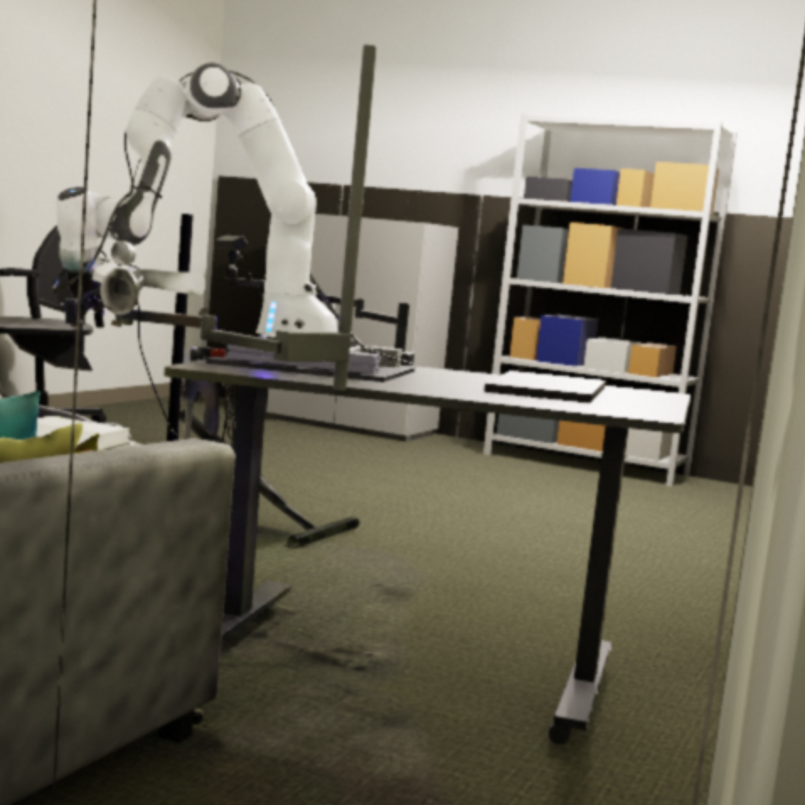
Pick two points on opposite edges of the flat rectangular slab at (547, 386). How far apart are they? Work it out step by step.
True size ≈ 26.7 cm
Edge pixels: (488, 381), (601, 392)
Size in the image = √((601 - 488)² + (392 - 381)²) = 114 px
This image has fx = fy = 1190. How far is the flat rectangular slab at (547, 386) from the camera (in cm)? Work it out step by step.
Distance = focal length · true size / size in the image = 1190 · 26.7 / 114 = 278.7 cm
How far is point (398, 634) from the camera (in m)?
3.329
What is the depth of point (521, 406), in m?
2.575
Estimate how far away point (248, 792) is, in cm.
230.3
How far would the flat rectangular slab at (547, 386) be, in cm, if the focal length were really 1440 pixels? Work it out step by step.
Distance = focal length · true size / size in the image = 1440 · 26.7 / 114 = 337.3 cm
